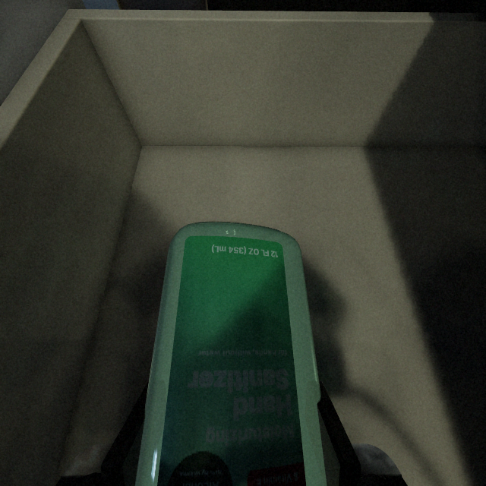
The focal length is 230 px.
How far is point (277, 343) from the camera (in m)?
0.092
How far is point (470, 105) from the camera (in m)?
0.191
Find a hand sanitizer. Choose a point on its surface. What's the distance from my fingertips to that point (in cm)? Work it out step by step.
Where the fingertips would meet: pixel (236, 386), depth ≈ 11.2 cm
Hand sanitizer: pixel (260, 394), depth ≈ 8.2 cm
Forward = object depth − fingertip depth = 8.2 − 11.2 = -3.0 cm
Right of the fingertips ≈ 0.9 cm
Down from the fingertips ≈ -1.6 cm
Total distance = √(forward² + right² + down²) = √((-3.0)² + 0.9² + (-1.6)²) = 3.5 cm
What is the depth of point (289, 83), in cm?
17.5
